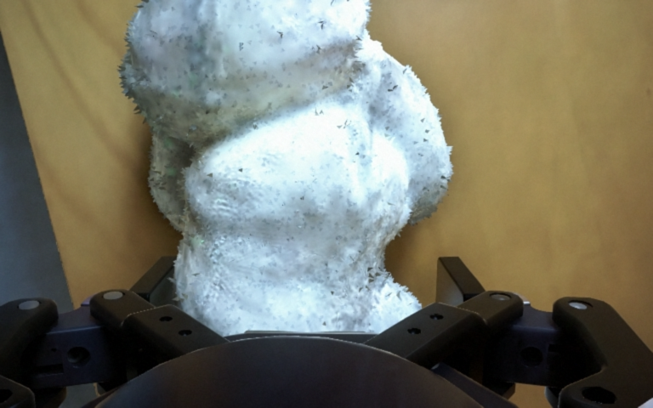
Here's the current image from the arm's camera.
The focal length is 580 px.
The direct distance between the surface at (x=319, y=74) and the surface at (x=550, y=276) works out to 13 cm.
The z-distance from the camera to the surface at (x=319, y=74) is 16 cm.
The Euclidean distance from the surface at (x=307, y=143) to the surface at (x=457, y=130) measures 9 cm.
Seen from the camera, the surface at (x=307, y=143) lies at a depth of 16 cm.
